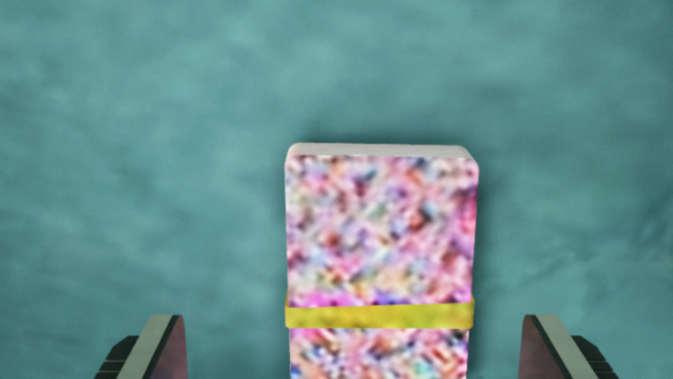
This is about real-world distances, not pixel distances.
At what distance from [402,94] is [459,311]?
2.72 inches

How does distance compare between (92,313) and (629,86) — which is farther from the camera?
(92,313)

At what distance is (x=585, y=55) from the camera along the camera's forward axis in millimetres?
203

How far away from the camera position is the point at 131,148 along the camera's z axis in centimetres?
21.1

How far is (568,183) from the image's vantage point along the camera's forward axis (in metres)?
0.21

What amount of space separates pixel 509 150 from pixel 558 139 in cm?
1.5

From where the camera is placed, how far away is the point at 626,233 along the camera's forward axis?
22.0cm

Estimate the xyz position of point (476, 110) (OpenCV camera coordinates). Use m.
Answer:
(0.043, -0.024, 0.208)

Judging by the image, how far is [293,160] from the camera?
0.645 feet

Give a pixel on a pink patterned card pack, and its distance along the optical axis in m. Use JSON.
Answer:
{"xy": [398, 272], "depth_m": 0.207}

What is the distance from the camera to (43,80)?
0.20m

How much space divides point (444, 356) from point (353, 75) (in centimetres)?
9.3

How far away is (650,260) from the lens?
0.22 m

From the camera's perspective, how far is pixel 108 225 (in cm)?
21.8

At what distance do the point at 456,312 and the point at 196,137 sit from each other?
3.81 inches

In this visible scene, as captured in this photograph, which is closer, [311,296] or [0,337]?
[311,296]

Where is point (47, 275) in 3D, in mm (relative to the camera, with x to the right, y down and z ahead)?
(-95, 28, 224)
